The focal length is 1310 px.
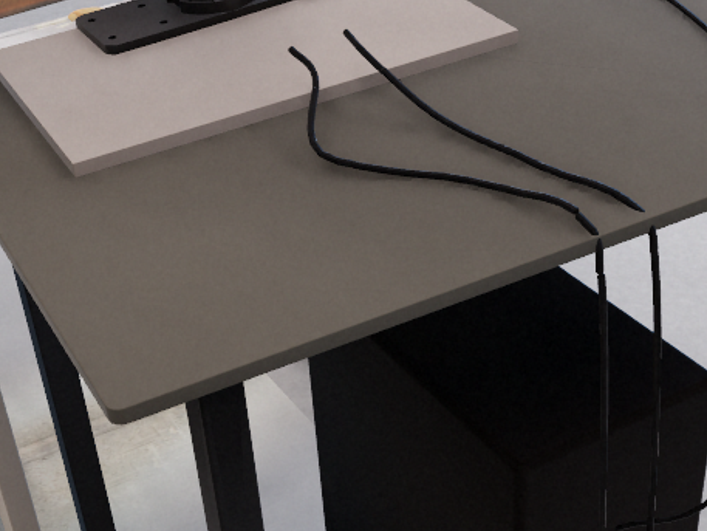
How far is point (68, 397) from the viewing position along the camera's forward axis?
1.014 metres

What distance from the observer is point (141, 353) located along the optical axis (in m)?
0.645

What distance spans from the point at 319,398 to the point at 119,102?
35.9 cm

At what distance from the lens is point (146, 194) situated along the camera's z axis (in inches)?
30.71

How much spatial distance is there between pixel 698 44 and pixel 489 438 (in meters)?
0.295

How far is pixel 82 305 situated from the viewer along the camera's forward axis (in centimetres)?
68.5

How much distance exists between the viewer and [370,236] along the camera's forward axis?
724mm

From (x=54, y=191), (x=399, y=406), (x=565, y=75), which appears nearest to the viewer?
(x=54, y=191)

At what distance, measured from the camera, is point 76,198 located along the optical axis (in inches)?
30.75

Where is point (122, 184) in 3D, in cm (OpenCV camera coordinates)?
(-13.9, -4.8, 79.2)

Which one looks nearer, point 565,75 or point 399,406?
point 565,75

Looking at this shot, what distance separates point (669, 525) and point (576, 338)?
155 millimetres

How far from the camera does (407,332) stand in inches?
38.55

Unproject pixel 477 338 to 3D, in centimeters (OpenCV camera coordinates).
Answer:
(9.0, 5.4, 96.7)

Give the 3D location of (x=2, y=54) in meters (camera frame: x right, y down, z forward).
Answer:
(-0.252, -0.150, 0.944)

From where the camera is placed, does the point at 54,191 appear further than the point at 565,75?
No

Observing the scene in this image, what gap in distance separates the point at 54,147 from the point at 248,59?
15.4 centimetres

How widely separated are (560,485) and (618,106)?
0.815 ft

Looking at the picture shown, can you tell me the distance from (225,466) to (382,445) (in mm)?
374

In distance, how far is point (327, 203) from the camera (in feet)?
2.483

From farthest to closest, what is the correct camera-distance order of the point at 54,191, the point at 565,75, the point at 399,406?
the point at 399,406 → the point at 565,75 → the point at 54,191

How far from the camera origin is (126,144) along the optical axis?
0.813 metres
